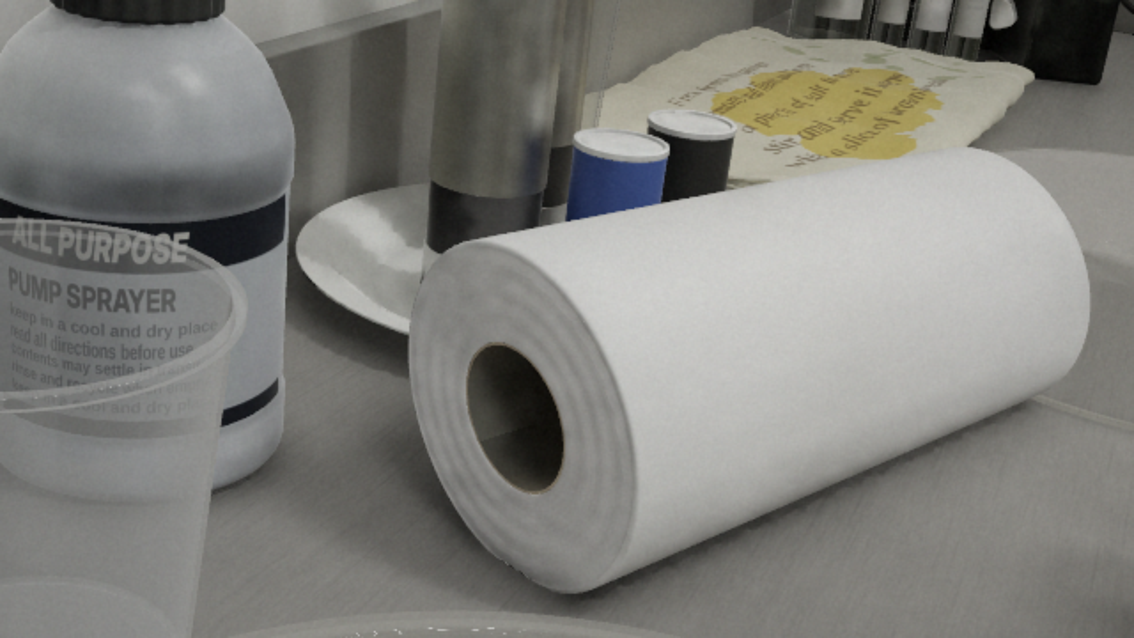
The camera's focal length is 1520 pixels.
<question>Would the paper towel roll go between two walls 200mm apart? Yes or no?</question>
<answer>Yes</answer>
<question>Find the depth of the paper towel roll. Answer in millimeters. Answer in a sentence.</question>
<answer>It's 457mm away.</answer>
